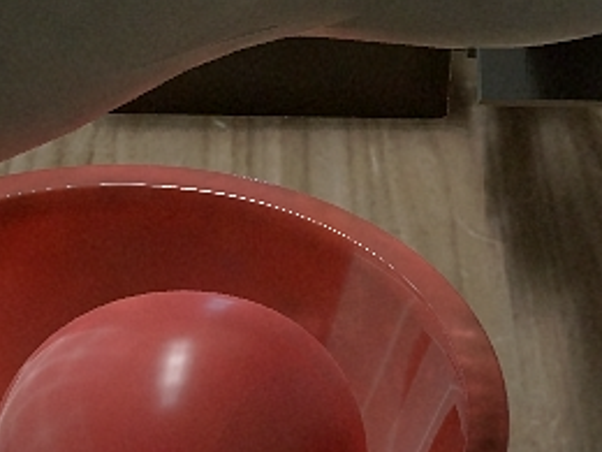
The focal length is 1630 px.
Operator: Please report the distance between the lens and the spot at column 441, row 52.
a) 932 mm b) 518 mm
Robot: b
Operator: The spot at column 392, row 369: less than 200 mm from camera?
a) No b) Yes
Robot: a
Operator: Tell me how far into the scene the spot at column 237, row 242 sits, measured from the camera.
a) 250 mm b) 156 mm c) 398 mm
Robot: c
